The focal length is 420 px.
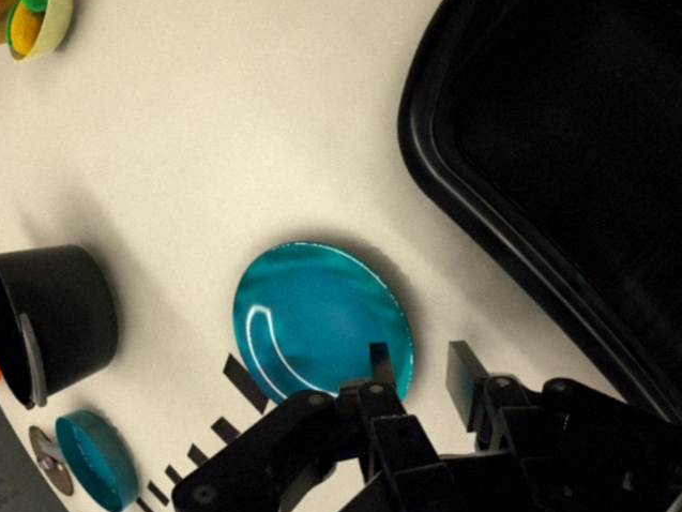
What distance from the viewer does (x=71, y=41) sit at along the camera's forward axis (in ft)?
0.884

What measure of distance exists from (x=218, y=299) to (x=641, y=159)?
0.753 feet

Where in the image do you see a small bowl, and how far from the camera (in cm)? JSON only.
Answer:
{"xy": [57, 12], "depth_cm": 23.7}

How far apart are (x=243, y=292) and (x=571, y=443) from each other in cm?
16.8

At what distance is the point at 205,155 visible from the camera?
0.227 metres

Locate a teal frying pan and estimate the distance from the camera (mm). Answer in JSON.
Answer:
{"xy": [103, 483], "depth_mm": 367}

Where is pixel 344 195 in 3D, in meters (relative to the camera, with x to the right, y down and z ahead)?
(0.002, -0.029, 0.197)

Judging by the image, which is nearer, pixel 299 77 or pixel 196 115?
pixel 299 77

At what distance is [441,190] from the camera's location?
0.480 feet

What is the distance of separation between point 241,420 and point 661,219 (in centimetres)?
25.8

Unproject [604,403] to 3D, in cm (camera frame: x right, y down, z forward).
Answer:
(7.7, 4.3, 10.1)

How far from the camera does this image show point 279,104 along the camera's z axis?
0.202 meters

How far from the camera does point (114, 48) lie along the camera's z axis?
0.247 metres

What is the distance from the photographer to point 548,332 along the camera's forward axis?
168 mm

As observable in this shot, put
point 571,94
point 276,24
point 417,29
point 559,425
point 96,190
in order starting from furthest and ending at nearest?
point 96,190
point 276,24
point 417,29
point 571,94
point 559,425

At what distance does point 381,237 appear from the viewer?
0.193m

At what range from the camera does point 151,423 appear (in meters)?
0.299

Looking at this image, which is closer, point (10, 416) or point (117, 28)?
point (117, 28)

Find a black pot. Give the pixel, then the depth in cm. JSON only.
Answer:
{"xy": [64, 310], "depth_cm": 23.8}

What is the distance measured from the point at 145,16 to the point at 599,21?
26.7 centimetres
